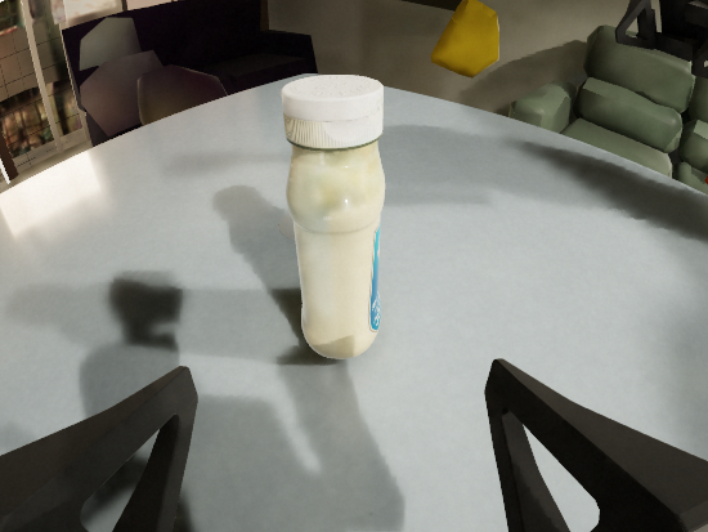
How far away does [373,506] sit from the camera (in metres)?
0.150

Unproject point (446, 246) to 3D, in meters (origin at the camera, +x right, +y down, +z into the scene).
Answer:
(0.068, -0.014, 0.289)

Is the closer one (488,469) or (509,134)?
(488,469)

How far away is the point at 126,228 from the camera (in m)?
0.312

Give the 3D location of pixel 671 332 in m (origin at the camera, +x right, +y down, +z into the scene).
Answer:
(0.220, 0.049, 0.213)

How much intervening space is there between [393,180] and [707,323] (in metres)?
0.303

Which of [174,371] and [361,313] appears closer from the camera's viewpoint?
[174,371]

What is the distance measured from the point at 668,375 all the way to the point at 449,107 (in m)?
0.475

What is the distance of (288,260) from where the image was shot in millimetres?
277

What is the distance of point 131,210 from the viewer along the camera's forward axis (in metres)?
0.336

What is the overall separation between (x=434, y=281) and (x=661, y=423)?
0.172 m

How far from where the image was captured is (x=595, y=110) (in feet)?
5.044

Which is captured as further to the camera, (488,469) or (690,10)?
(690,10)

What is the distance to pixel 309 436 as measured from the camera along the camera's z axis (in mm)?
177

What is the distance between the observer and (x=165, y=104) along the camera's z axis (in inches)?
48.68

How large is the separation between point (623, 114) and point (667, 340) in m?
1.773

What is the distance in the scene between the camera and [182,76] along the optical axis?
125.3 centimetres
